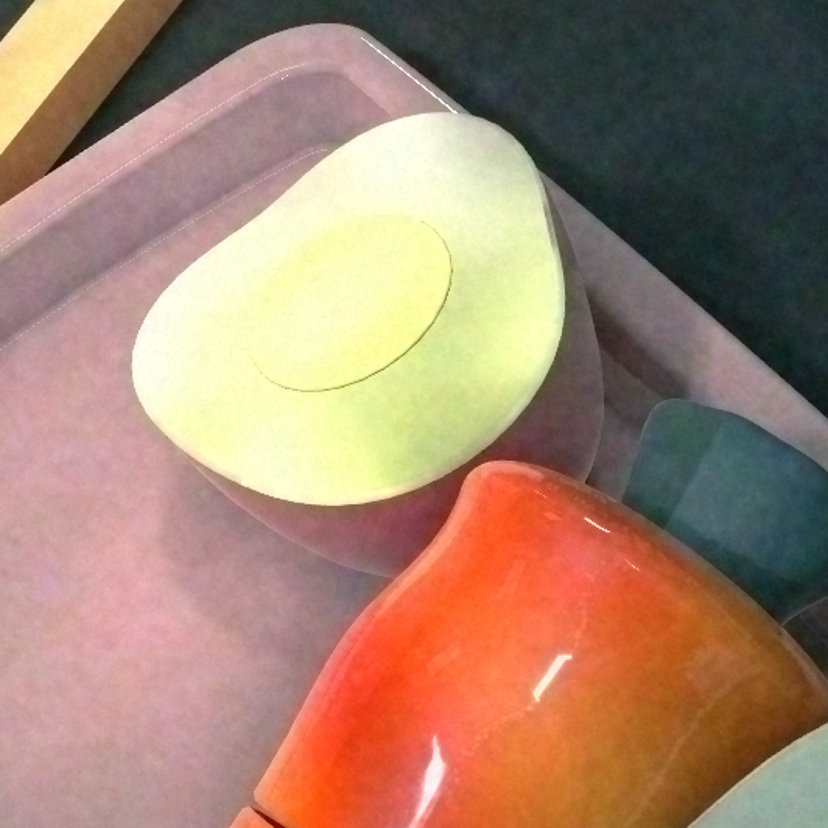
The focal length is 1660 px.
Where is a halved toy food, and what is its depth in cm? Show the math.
Position in the image: (341, 430)
Opposite edges: (184, 455), (575, 255)
Apparent size = √((575 − 184)² + (455 − 255)²) = 439 px
Real size ≈ 4.3 cm
Distance = focal length × real size / apparent size = 1660 × 4.3 / 439 = 16.3 cm
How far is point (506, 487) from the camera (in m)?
0.131
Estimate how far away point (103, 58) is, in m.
0.284
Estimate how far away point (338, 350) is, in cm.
16.5
